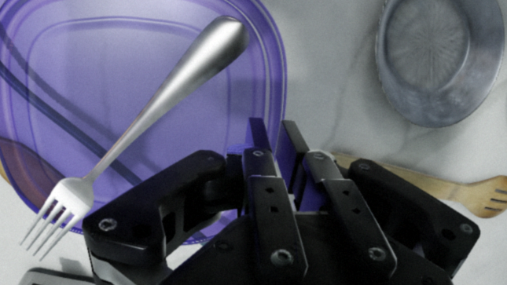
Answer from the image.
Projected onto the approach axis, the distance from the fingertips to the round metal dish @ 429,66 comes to 0.08 metres.
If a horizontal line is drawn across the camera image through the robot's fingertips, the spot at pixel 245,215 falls below it.
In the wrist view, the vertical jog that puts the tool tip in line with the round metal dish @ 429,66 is 0.03 metres up.
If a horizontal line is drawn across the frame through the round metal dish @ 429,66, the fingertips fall below it.
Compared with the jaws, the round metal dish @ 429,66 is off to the right.
